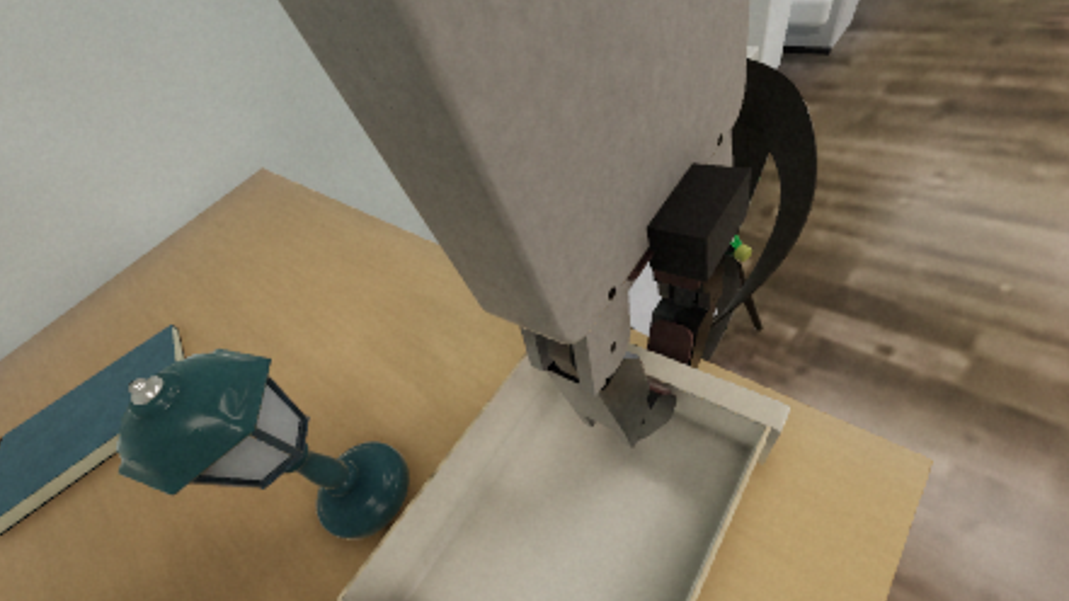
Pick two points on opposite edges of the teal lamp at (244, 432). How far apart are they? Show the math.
Real size ≈ 18.4 cm
Opposite edges: (128, 403), (409, 474)
Size in the image = √((409 - 128)² + (474 - 403)²) = 290 px
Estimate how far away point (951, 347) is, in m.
1.032
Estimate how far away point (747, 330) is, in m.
1.191
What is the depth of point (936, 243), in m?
1.201
